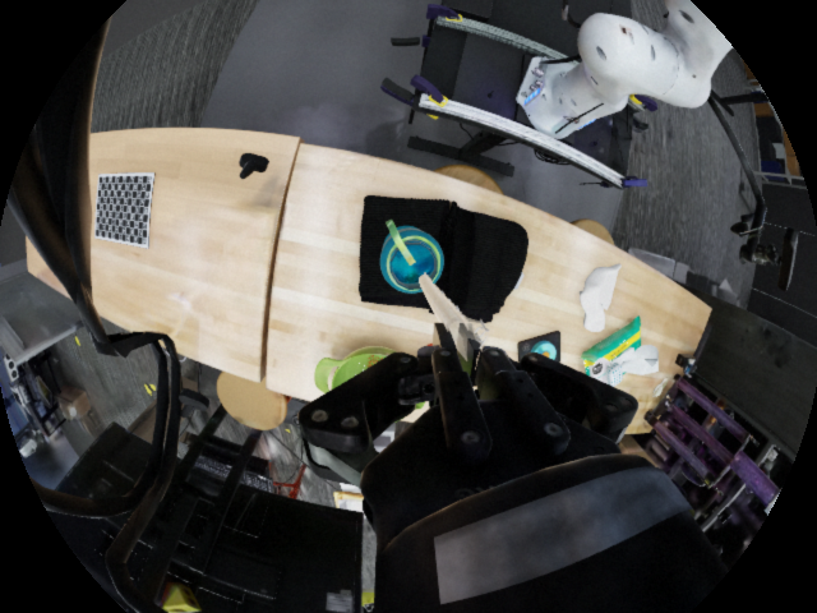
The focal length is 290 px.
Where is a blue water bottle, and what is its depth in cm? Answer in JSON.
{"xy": [400, 257], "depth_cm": 45.6}
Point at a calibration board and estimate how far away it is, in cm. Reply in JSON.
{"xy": [115, 213], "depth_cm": 47.3}
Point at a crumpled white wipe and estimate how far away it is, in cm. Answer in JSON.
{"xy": [591, 303], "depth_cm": 60.2}
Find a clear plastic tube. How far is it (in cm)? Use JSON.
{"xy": [437, 303], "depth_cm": 20.7}
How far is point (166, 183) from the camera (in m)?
0.478
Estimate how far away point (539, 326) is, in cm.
65.2
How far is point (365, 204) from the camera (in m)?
0.532
